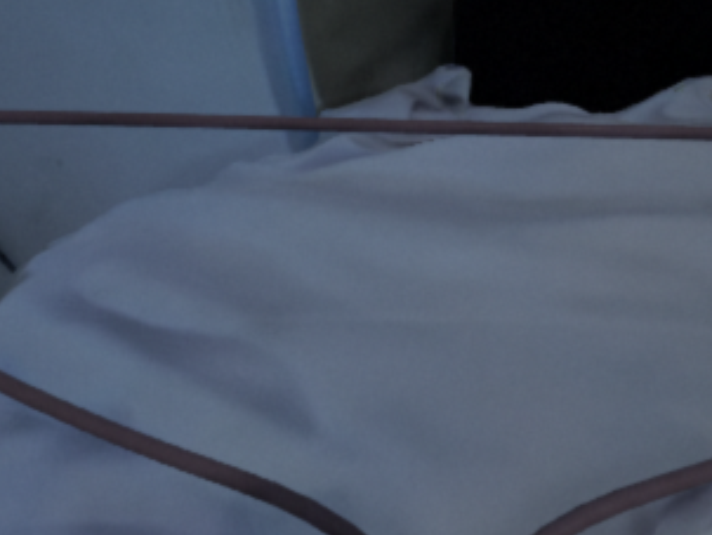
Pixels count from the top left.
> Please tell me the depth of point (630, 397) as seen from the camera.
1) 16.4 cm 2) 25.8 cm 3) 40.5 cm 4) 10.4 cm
4
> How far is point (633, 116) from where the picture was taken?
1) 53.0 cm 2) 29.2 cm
2
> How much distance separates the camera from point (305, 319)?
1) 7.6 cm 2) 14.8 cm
2
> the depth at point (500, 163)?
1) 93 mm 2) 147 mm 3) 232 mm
3
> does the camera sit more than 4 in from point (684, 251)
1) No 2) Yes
2
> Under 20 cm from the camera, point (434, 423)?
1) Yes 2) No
1
